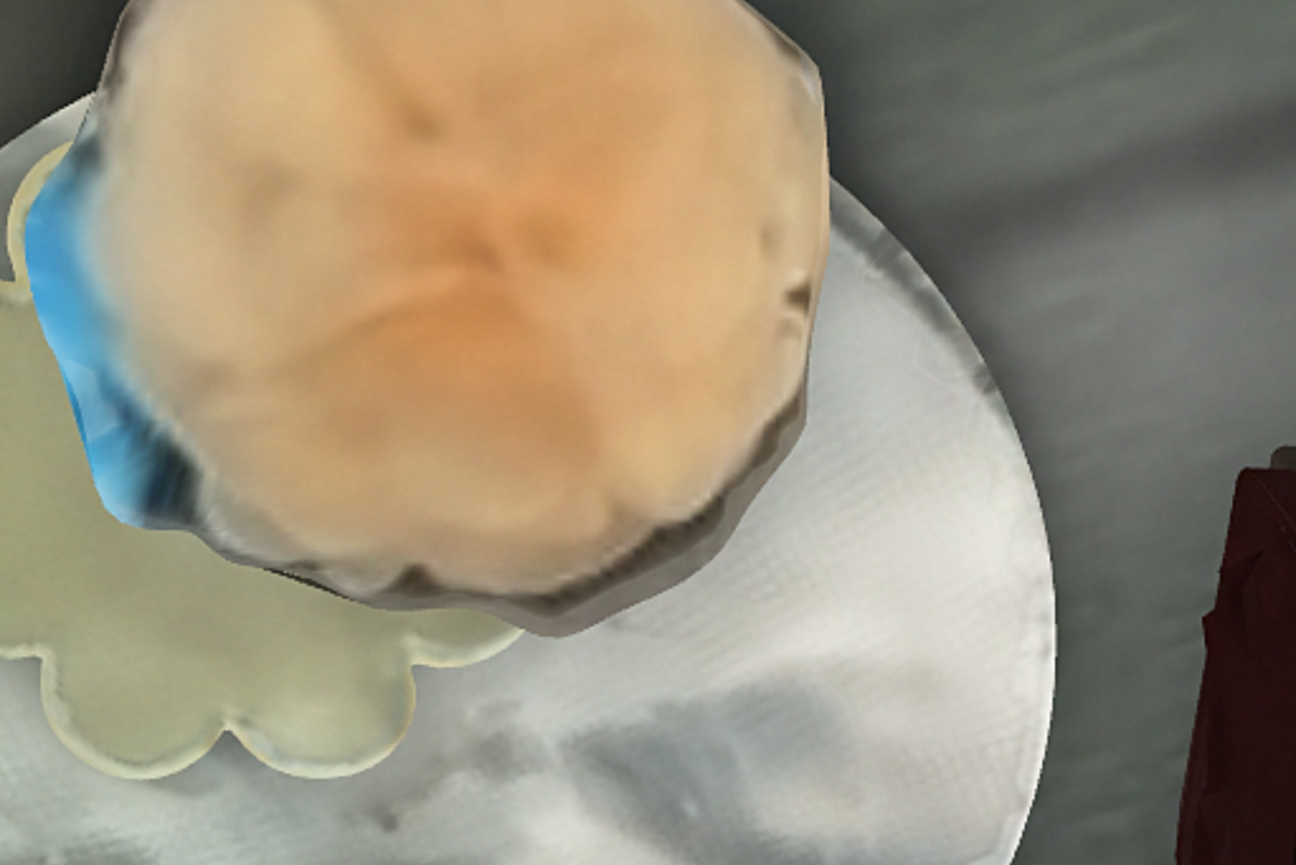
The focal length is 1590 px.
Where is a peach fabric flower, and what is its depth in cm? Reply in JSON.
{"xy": [493, 201], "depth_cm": 9.9}
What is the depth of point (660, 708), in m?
0.119
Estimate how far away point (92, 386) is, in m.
0.101
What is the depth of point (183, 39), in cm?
9.5
